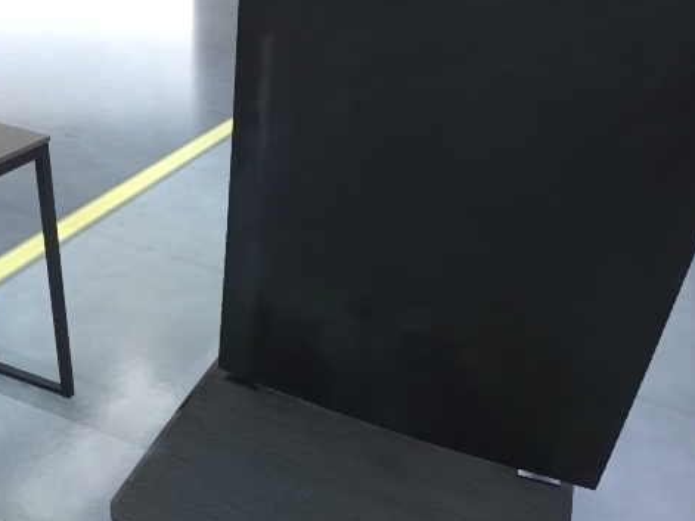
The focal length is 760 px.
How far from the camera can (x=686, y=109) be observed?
108.8 cm

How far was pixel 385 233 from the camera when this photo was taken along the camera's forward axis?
4.295 ft

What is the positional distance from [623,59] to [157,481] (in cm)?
99.9

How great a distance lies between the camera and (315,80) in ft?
4.046

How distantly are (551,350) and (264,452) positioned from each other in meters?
0.544

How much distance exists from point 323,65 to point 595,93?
16.33 inches

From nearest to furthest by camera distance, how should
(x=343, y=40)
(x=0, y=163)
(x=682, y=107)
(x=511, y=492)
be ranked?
(x=682, y=107) < (x=343, y=40) < (x=511, y=492) < (x=0, y=163)

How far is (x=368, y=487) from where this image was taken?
1.353 metres

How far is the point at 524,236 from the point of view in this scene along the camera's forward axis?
1234 mm

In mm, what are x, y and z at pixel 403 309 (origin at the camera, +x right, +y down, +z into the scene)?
(100, 87, 1361)

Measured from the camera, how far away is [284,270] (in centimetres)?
141.5

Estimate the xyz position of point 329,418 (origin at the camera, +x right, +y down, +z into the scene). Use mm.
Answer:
(-35, 311, 1498)

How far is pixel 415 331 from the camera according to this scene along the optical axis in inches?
54.02

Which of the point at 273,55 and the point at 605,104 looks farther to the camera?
the point at 273,55

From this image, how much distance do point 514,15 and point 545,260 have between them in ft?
1.273

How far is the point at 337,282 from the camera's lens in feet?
4.543

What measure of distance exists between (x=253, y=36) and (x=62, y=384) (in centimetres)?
164.1

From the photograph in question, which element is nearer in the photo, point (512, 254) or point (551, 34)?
point (551, 34)

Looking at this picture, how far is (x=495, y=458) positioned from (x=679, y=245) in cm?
52.6

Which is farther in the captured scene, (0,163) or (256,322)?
(0,163)

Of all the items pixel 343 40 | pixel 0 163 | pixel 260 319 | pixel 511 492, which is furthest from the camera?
pixel 0 163

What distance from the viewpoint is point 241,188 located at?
4.521ft

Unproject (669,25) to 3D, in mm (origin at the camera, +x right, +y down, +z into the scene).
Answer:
(433, -317, 1045)
